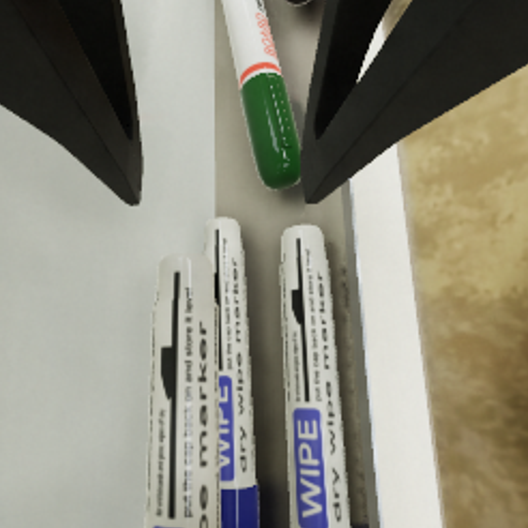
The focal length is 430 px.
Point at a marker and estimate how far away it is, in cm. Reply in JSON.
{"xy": [183, 359], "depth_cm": 9.9}
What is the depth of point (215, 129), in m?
0.20
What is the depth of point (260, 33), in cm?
17.7
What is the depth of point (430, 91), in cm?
5.6
